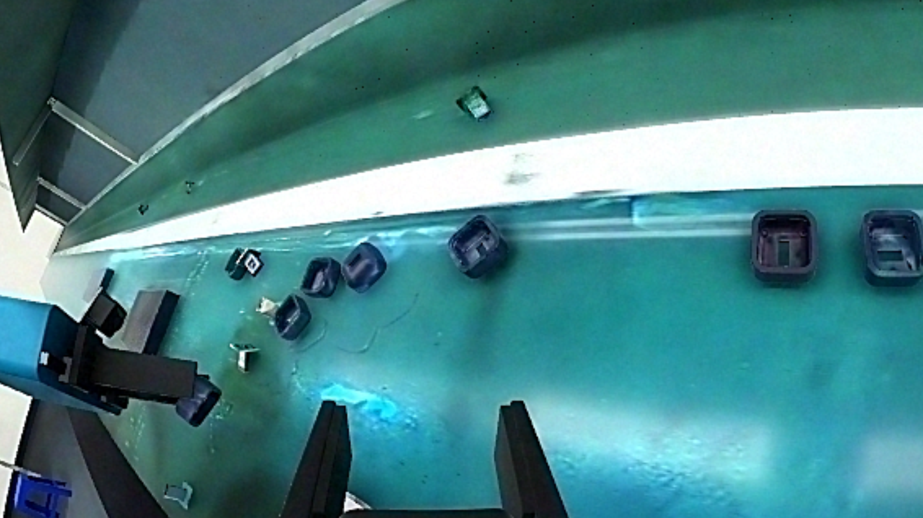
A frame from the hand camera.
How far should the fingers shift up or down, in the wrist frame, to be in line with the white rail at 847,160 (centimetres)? up by 8.6
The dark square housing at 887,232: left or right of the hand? right
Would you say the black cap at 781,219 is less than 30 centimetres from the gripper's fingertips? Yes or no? Yes.
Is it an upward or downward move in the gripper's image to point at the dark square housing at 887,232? up
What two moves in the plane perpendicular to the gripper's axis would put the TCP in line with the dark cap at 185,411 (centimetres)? left by 14.6, then down by 8.2
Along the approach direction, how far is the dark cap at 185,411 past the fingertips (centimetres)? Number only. 9.5
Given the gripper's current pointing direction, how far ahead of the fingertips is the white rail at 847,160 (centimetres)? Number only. 5.5
